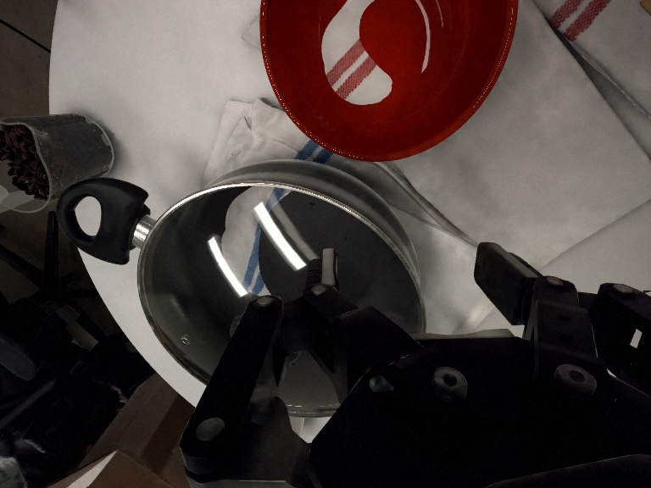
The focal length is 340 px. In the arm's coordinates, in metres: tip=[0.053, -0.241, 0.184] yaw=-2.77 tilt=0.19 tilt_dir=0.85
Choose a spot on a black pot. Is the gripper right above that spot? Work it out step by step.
Black pot: at (119, 225)
Spot straight below the gripper: (396, 167)
Offset right in the image ≈ -0.214 m
Offset up in the image ≈ -0.018 m
Image right, in the arm's axes = (cos(yaw), sin(yaw)) = (cos(-2.77), sin(-2.77)) = (-0.932, -0.363)
Image up, in the arm's axes = (-sin(yaw), cos(yaw)) = (0.363, -0.932)
Move = offset right * image right + offset up * image up = -0.214 * (-0.932, -0.363) + (-0.018) * (0.363, -0.932) = (0.193, 0.094) m
Goal = tip + move = (0.053, -0.241) + (0.193, 0.094) = (0.246, -0.147) m
Distance to move = sqrt(0.193^2 + 0.094^2) = 0.215 m
Lined up (within 0.02 m)? 0.215 >= 0.02, so no
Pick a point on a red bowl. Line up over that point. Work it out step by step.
Red bowl: at (440, 40)
Spot straight below the gripper: (396, 167)
Offset right in the image ≈ 0.027 m
Offset up in the image ≈ 0.099 m
Image right, in the arm's axes = (cos(yaw), sin(yaw)) = (cos(-2.77), sin(-2.77)) = (-0.932, -0.363)
Image up, in the arm's axes = (-sin(yaw), cos(yaw)) = (0.363, -0.932)
Move = offset right * image right + offset up * image up = 0.027 * (-0.932, -0.363) + 0.099 * (0.363, -0.932) = (0.011, -0.102) m
Goal = tip + move = (0.053, -0.241) + (0.011, -0.102) = (0.064, -0.343) m
Distance to move = sqrt(0.011^2 + (-0.102)^2) = 0.103 m
Lined up to begin with (within 0.02 m)? 0.103 >= 0.02, so no
